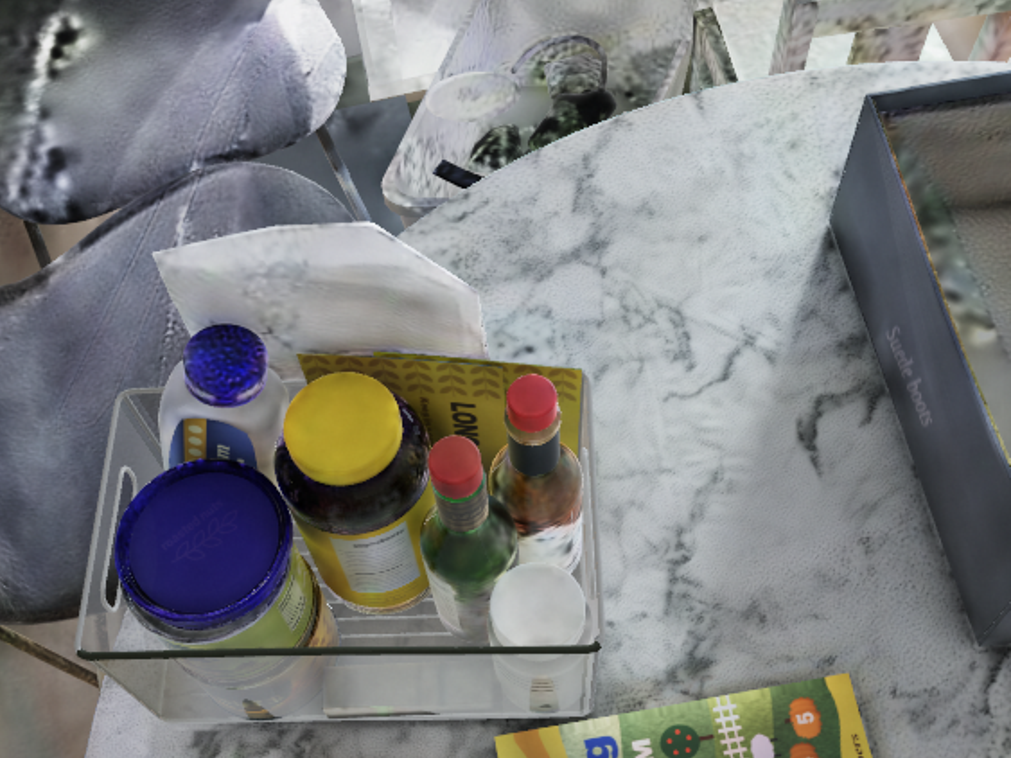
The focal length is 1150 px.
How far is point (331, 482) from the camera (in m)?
0.542
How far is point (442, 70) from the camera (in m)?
1.641
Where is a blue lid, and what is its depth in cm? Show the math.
Location: (237, 520)
Edges: (140, 607), (269, 477)
Size in pixels = sqrt((269 - 140)^2 + (607 - 477)^2) = 183 px
Real size: about 8.6 cm
Distance = focal length * real size / size in pixels = 1150 * 8.6 / 183 = 54.0 cm
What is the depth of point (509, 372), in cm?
57.2
